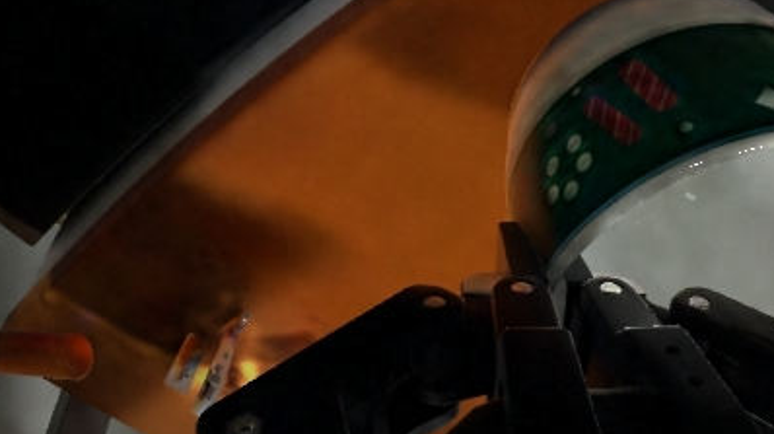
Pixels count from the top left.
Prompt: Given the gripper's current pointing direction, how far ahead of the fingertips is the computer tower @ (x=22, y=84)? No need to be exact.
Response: 0.28m

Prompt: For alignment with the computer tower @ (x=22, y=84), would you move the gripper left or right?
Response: left

